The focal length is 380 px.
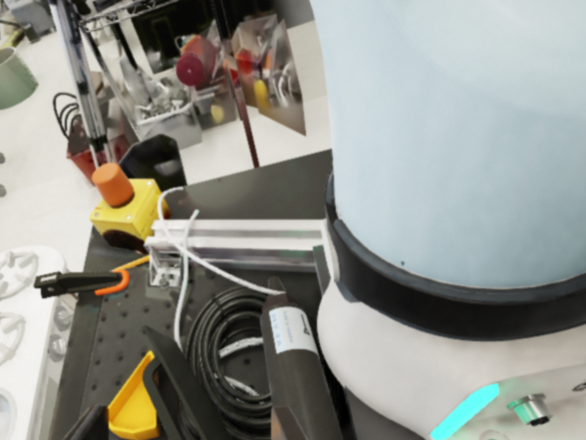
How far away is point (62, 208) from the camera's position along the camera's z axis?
1.622 m

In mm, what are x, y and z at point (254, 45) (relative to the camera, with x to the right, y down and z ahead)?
(-205, -808, 1834)

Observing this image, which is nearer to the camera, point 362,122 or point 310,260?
point 362,122

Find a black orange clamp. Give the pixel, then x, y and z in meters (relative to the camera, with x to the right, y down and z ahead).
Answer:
[97, 281], at (-0.228, 0.071, 0.396)

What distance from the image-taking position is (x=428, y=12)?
0.313 feet

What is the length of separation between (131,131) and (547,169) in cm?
193.6

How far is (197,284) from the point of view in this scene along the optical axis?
40.2cm

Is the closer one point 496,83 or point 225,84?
point 496,83

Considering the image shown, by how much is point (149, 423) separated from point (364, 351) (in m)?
0.205

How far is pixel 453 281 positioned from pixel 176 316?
10.84 inches

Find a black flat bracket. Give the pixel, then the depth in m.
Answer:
(217, 430), 0.262 m

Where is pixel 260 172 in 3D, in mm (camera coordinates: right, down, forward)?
(-52, -65, 537)

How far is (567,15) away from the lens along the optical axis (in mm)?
93

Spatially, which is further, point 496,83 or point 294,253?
point 294,253

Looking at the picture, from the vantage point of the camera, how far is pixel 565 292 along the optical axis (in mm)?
151

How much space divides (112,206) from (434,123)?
0.405m

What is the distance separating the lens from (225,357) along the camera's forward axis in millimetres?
343

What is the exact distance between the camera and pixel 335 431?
234mm

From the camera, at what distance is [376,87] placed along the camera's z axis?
0.115 m
